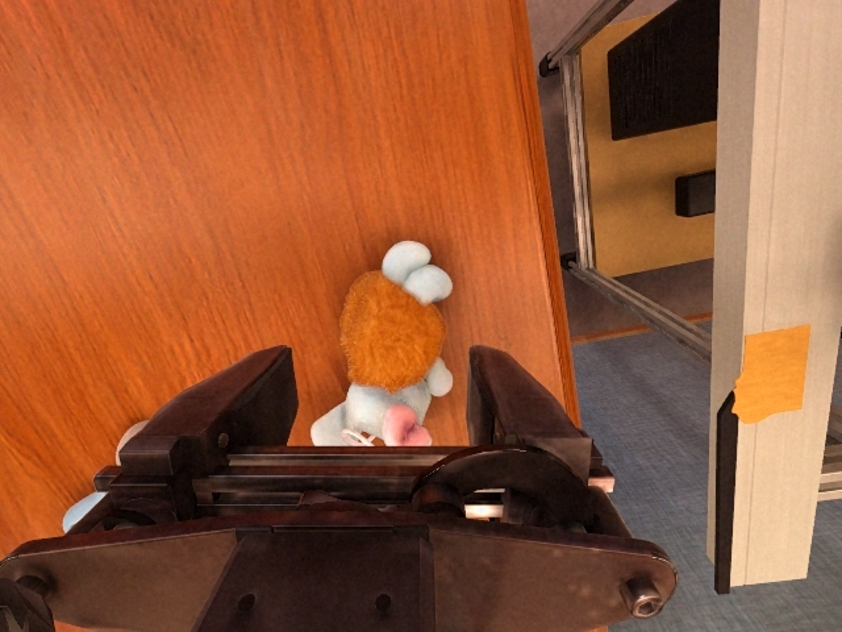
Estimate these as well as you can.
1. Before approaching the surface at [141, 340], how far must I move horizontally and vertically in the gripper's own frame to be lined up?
12.0 cm to the left; 1.1 cm down.
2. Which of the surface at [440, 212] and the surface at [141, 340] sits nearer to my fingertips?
The surface at [440, 212].
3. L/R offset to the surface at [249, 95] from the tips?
5.4 cm to the left.
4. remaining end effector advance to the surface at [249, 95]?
Around 6.2 cm.
